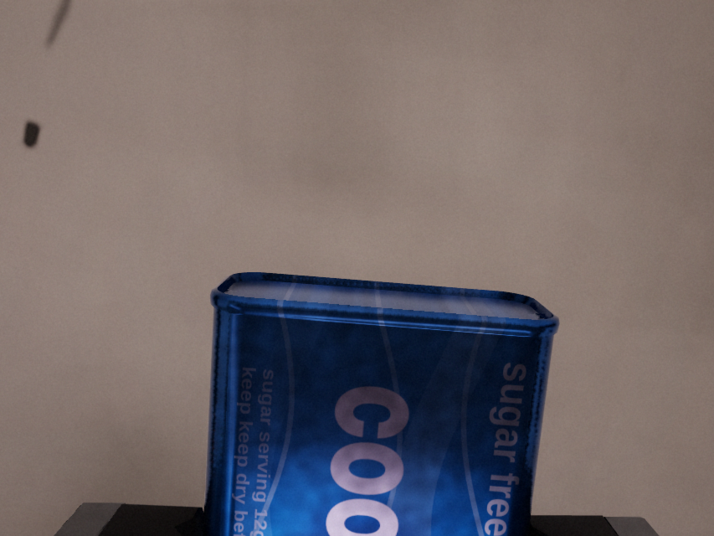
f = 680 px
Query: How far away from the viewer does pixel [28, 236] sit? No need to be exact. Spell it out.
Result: Twenty centimetres.
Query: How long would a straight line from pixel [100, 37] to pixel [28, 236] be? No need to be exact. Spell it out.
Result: Six centimetres.
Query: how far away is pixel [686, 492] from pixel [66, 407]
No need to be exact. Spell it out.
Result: Nineteen centimetres.
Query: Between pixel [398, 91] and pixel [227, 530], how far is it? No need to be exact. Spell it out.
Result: Fourteen centimetres.
